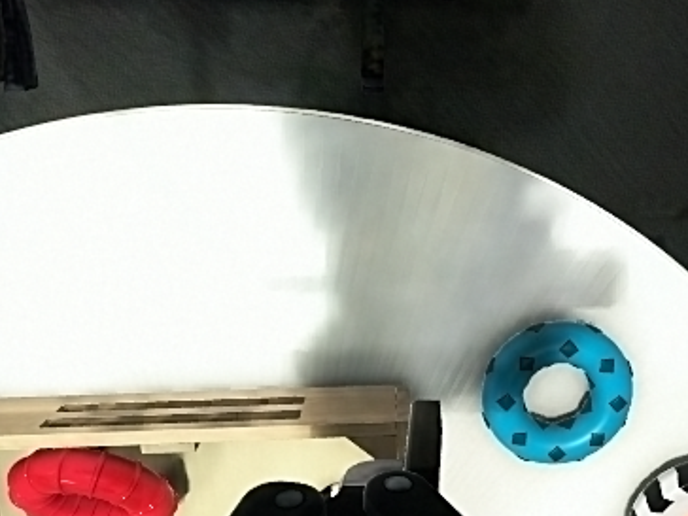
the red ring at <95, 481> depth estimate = 0.372 m
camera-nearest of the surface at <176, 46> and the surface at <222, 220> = The surface at <222, 220>
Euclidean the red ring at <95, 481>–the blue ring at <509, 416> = 0.238 m
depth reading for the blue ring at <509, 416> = 0.389 m
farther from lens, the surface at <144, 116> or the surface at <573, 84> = The surface at <573, 84>
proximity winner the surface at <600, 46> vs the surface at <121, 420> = The surface at <121, 420>
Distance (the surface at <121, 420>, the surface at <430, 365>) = 0.187 m
